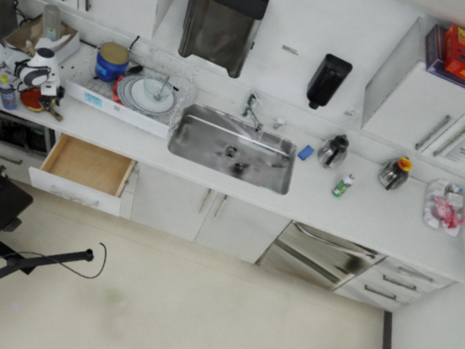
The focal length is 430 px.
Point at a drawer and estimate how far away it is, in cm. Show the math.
Position in the image: (381, 261)
Edge pixels: (380, 259), (447, 284)
Size in the image = sqrt((447 - 380)^2 + (284 - 259)^2) = 72 px
Real size: about 45.6 cm
Distance = focal length * real size / size in the image = 430 * 45.6 / 72 = 272.3 cm
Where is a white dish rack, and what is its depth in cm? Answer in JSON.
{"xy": [90, 96], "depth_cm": 219.5}
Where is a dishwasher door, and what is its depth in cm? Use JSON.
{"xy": [325, 262], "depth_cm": 275.9}
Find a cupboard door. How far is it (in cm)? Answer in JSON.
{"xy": [422, 107], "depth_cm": 196.9}
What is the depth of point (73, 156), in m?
2.309
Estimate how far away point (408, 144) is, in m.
2.176
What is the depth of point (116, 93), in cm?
228.5
